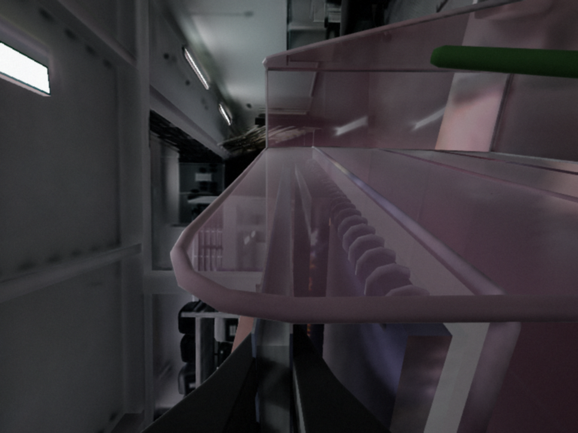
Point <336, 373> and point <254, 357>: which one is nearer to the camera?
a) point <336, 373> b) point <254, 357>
b

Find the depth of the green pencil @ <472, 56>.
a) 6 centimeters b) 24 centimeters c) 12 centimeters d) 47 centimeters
c

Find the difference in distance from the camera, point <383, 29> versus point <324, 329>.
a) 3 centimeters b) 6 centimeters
a

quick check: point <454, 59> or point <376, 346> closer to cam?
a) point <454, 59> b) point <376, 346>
b

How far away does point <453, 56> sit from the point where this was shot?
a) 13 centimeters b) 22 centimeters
a

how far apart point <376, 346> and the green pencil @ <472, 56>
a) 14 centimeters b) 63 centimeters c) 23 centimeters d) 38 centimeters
a

